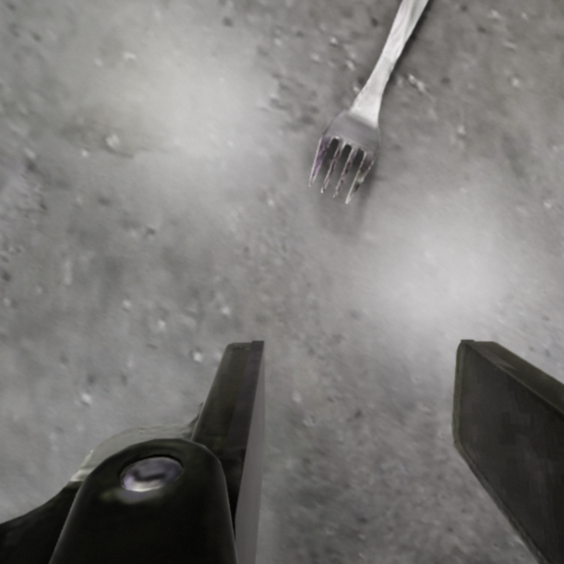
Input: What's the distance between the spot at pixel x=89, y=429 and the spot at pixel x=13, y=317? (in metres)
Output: 0.058m
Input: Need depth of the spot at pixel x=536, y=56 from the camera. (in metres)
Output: 0.177m
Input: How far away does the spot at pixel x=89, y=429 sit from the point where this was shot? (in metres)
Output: 0.175m
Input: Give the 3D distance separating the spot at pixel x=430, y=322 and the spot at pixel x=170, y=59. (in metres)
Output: 0.161m
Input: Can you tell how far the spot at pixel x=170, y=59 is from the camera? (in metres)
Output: 0.175m
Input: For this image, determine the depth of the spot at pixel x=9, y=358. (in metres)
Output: 0.174m
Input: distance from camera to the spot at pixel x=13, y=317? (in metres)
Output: 0.174m
